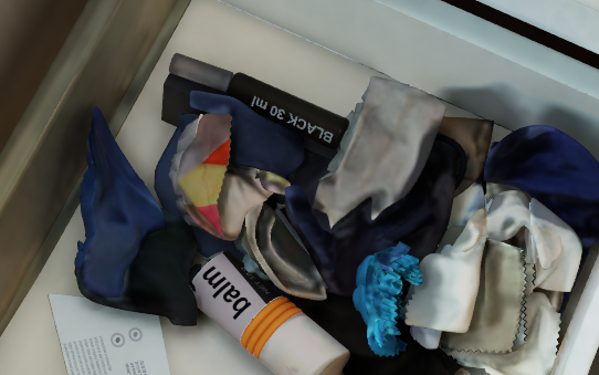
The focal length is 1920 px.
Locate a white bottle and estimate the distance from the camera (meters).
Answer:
[220, 287], 0.963 meters

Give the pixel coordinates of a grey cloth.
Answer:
(400, 116)

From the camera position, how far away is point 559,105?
3.272 feet

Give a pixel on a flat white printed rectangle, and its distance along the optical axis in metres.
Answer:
(111, 341), 0.971 metres

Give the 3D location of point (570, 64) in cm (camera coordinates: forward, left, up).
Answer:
(98.1, -13.9, 6.3)

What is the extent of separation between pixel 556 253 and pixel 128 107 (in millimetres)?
240

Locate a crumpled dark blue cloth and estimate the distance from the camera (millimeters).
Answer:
(107, 248), 955 millimeters

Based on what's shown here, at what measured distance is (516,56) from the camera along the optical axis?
0.980m

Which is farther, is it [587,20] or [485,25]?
[485,25]

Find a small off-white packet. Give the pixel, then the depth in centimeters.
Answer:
(440, 288), 93.2 centimeters

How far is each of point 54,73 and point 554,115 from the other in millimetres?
262

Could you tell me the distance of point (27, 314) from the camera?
975mm

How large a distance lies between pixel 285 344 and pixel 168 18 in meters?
0.208

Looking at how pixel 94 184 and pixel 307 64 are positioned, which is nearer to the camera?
pixel 94 184

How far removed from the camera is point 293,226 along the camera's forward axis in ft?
3.146

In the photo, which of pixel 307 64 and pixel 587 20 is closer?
pixel 587 20

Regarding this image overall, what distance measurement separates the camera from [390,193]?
3.125 ft

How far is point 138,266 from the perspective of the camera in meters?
0.967

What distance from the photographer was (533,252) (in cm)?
96.6

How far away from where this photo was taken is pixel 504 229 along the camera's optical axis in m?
0.964

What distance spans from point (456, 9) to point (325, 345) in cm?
18.8

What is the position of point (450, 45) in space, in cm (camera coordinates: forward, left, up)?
(99.3, -7.8, 7.3)
